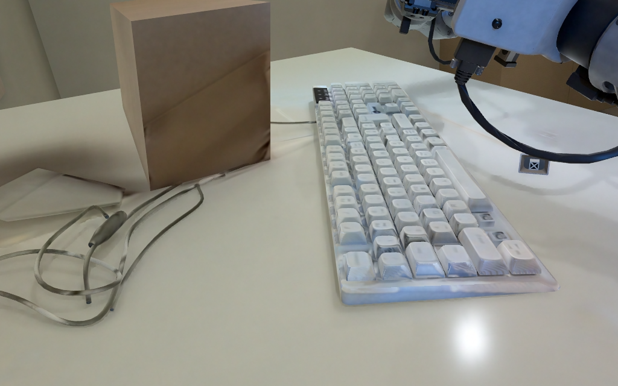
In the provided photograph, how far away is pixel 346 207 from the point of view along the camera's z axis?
34.0cm

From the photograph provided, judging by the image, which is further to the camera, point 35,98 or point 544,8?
point 35,98

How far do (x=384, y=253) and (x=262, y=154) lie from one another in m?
0.237

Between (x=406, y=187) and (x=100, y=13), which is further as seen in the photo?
(x=100, y=13)

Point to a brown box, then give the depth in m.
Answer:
(187, 49), 0.417 m

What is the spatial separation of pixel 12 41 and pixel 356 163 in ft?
4.409

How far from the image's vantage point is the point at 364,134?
47.1 cm

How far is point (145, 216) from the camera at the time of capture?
0.400 m

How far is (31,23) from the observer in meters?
1.826

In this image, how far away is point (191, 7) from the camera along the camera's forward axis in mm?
463

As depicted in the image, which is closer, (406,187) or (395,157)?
(406,187)

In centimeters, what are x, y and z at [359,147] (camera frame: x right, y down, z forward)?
(4.8, -4.3, 44.3)

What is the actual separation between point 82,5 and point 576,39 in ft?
7.061

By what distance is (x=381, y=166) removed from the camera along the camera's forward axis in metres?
0.400

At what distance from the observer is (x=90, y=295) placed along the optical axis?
0.304 m

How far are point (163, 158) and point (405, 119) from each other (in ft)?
0.823

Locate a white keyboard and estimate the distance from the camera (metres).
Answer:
(416,179), 0.374 metres

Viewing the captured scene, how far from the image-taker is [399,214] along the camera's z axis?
32.4 cm

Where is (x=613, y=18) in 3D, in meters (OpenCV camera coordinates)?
(0.176, -0.101, 0.274)
